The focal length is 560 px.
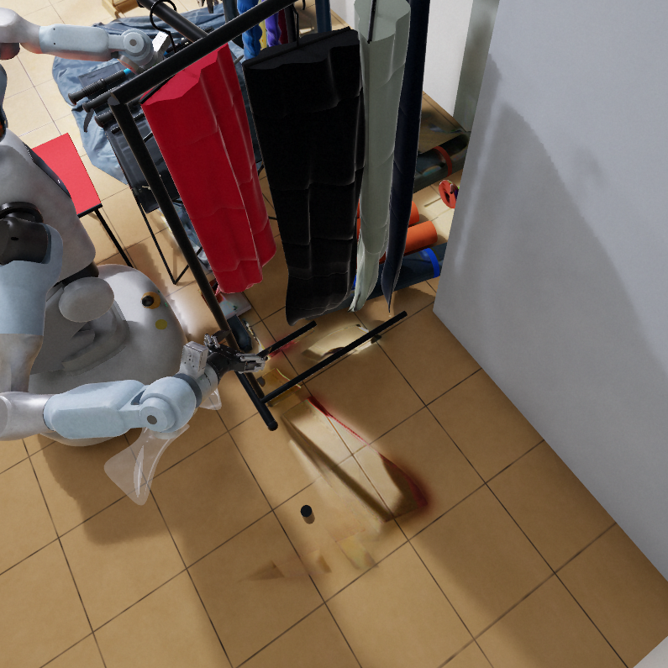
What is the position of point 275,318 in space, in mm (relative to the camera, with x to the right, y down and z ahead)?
(-220, -63, 2096)

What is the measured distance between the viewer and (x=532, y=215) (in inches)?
50.00

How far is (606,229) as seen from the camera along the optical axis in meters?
1.098

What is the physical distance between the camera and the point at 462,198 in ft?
4.865

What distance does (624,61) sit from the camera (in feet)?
2.827

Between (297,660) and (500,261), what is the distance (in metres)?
1.234

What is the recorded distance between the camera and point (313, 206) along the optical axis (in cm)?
138.6

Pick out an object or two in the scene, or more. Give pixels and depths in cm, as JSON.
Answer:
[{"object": "red hanging cloth", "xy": [240, 247], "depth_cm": 141.2}, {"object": "black hanging cloth", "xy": [314, 123], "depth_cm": 112.2}, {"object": "grey-green hanging cloth", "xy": [385, 27], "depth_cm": 102.6}]

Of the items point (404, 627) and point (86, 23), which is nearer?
point (404, 627)

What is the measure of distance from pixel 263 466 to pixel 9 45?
1428 mm

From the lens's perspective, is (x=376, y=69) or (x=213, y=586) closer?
(x=376, y=69)

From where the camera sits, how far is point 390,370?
1.984 m

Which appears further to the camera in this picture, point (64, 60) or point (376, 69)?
point (64, 60)

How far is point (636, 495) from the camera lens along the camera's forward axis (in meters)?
1.550

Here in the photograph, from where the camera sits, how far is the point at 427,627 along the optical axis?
1.641m

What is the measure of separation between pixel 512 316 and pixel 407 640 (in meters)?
0.957

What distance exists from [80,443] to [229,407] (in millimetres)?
482

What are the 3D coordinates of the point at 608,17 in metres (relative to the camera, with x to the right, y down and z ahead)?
(0.425, -0.491, 0.842)
